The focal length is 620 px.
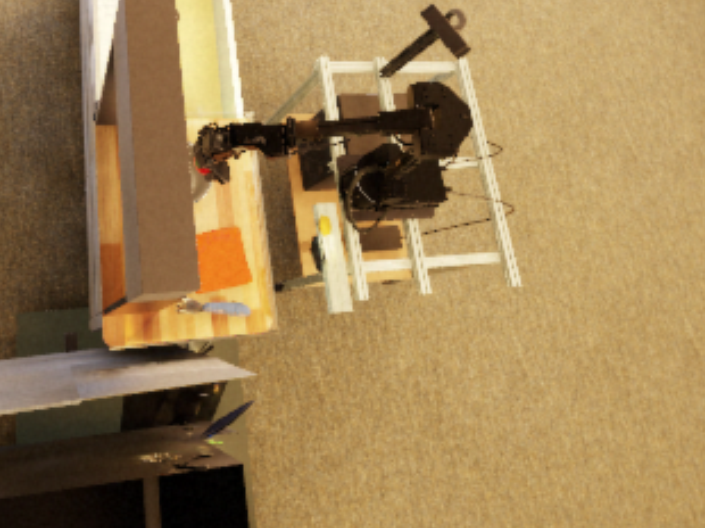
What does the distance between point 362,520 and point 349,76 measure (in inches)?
46.00

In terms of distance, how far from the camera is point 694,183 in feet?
7.82

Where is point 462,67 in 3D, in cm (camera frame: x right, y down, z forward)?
(23.1, -43.5, 139.5)

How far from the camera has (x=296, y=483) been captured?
1.65 metres

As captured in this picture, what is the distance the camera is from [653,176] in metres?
2.31

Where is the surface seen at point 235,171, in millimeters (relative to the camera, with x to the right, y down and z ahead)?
(-216, -170, 1126)

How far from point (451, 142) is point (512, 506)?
51.42 inches

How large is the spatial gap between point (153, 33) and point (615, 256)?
73.29 inches

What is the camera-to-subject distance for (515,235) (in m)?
2.04

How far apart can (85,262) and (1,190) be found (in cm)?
27.9

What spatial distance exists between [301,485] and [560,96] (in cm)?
145.4

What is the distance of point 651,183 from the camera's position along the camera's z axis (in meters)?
2.31

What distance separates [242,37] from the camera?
1.73 meters

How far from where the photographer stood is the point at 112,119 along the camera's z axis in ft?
3.29

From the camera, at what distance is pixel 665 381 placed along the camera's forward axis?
7.169 feet

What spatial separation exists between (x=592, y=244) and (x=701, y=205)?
0.47m

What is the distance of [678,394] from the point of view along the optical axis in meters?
2.20

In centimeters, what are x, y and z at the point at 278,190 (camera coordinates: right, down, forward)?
(-20.9, -20.9, 172.6)
